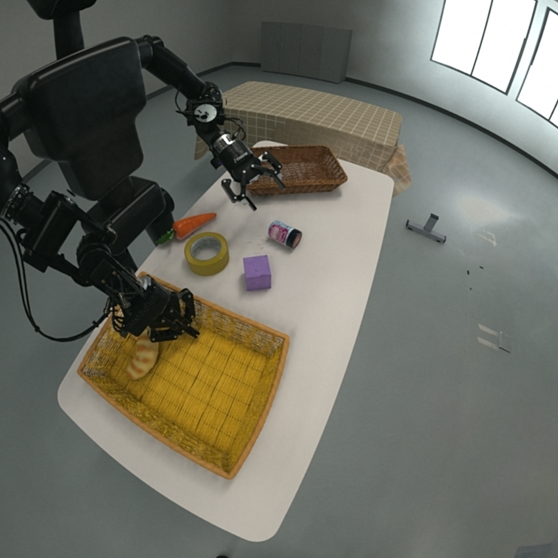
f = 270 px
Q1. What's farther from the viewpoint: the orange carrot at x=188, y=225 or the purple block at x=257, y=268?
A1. orange carrot

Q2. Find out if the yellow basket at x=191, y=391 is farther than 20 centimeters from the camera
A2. yes

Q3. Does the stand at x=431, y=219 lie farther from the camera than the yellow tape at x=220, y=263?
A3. yes

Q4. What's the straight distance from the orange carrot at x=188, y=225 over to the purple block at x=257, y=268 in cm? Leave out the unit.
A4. 25.6

